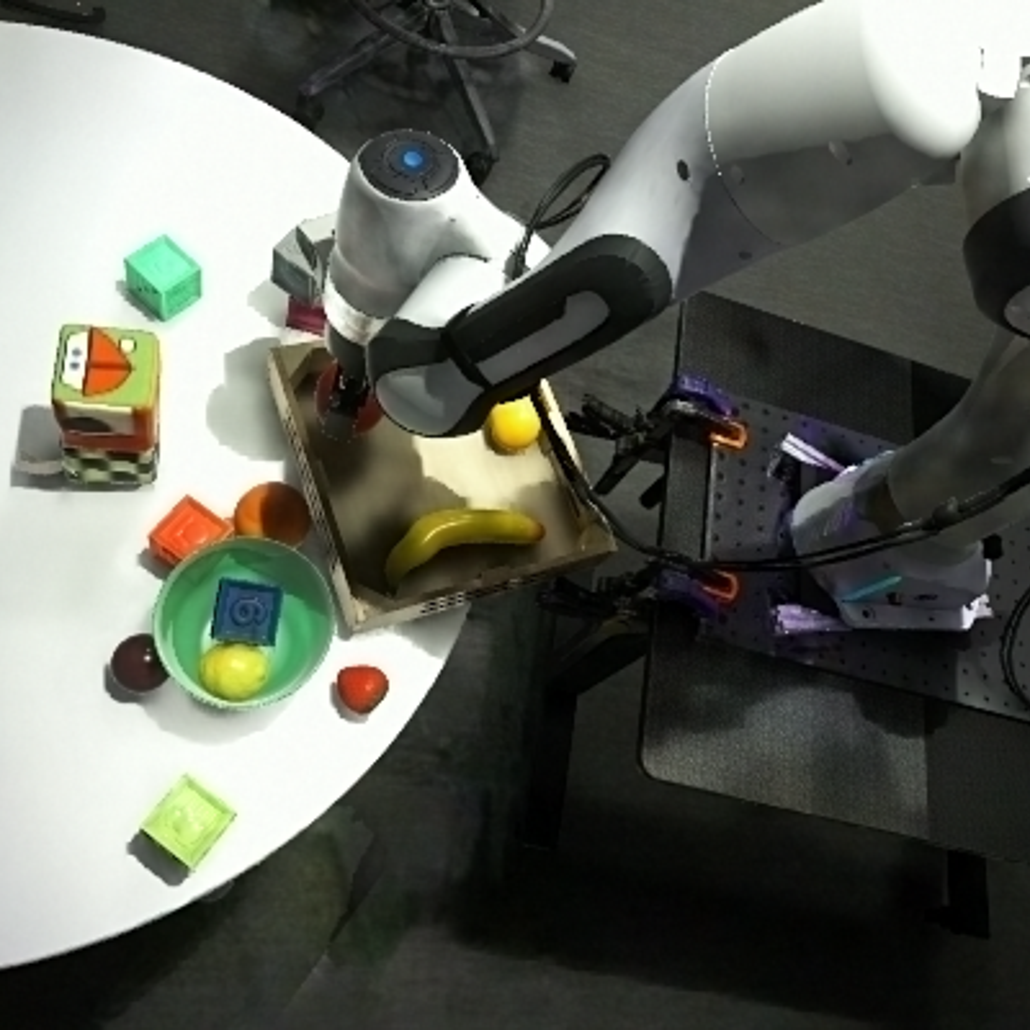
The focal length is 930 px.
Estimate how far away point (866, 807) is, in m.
0.930
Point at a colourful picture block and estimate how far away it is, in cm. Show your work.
Position in the image: (112, 379)
Edges: (102, 450), (109, 327)
Apparent size = sqrt((109 - 102)^2 + (450 - 327)^2) = 123 px
Real size ≈ 10.7 cm
Depth = focal length * real size / apparent size = 930 * 10.7 / 123 = 80.9 cm
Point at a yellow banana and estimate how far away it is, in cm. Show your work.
Position in the image: (500, 524)
Edges: (386, 566), (519, 513)
Apparent size = sqrt((519 - 386)^2 + (566 - 513)^2) = 143 px
Real size ≈ 15.0 cm
Depth = focal length * real size / apparent size = 930 * 15.0 / 143 = 97.6 cm
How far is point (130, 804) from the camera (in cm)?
79.0
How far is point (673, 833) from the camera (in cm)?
167.6
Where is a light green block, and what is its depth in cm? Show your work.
Position in the image: (176, 830)
Edges: (162, 800), (216, 843)
Apparent size = sqrt((216 - 162)^2 + (843 - 800)^2) = 69 px
Real size ≈ 5.6 cm
Depth = focal length * real size / apparent size = 930 * 5.6 / 69 = 75.5 cm
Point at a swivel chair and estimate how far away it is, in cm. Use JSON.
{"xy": [482, 24], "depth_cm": 216.9}
